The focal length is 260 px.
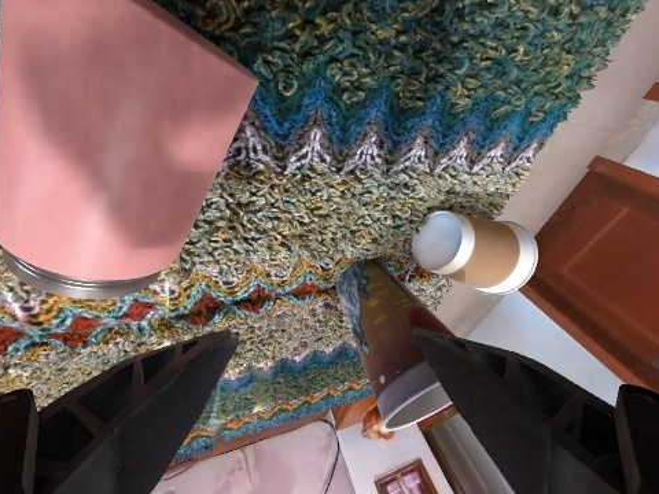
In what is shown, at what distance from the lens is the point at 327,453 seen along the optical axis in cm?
145.9

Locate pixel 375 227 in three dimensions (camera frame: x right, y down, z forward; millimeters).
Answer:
(39, -17, 232)

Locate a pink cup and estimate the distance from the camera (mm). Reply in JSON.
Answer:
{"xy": [77, 87], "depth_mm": 65}

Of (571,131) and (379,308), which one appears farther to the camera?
(571,131)

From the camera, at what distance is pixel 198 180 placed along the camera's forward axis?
0.099 m

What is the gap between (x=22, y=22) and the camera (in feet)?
0.199

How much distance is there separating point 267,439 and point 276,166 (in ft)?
5.678

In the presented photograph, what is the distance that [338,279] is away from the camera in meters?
0.261

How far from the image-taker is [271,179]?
0.168 meters

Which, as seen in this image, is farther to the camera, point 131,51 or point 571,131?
point 571,131

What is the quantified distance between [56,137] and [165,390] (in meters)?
0.074

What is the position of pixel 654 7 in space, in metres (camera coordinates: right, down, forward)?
(1.247, -0.922, 1.058)

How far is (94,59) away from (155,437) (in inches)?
3.70

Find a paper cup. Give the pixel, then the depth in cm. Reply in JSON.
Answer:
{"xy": [459, 239], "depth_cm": 21.7}

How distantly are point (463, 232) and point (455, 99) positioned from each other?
0.096m

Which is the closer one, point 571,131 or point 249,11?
point 249,11

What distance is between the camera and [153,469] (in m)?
0.064

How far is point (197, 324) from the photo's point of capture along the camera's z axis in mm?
216

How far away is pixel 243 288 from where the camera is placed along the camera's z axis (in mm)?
224
